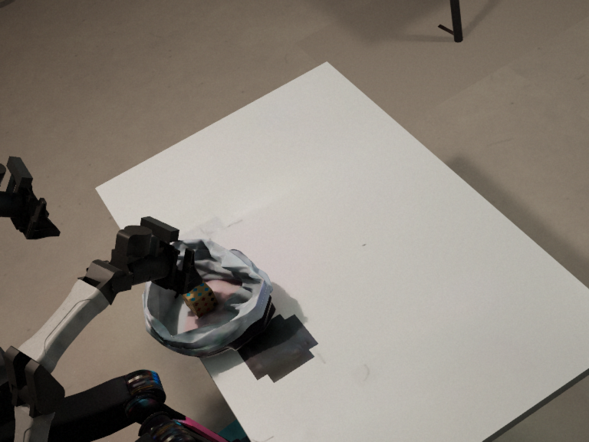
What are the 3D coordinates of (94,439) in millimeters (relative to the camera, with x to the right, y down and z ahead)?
(-511, 558, 2205)

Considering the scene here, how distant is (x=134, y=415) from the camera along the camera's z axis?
213.6cm

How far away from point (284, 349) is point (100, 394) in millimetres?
558

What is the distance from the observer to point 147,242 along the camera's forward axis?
5.767ft

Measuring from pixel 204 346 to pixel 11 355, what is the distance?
0.41 metres

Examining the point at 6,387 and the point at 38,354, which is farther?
the point at 6,387

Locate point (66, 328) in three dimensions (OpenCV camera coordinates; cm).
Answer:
(-43.8, 20.7, 165.5)

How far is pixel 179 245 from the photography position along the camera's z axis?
2010mm

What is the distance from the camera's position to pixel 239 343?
1.89 meters

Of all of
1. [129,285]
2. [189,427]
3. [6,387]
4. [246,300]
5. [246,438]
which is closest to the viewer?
[129,285]

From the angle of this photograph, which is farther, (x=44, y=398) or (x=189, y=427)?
(x=189, y=427)

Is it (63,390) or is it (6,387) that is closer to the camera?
(63,390)

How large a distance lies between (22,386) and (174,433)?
496 mm

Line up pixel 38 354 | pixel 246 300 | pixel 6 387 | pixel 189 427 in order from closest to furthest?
pixel 38 354, pixel 246 300, pixel 6 387, pixel 189 427

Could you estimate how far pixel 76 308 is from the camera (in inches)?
65.66

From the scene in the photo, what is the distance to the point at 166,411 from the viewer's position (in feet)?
7.18

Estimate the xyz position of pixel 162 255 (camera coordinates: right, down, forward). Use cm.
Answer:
(-28.0, 7.4, 183.6)

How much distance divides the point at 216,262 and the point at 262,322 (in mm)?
220

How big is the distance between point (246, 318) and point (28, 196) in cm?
55.2

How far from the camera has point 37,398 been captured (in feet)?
5.32

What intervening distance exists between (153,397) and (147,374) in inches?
3.30

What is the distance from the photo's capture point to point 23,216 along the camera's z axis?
6.262 feet

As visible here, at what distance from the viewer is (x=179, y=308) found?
203.8 centimetres
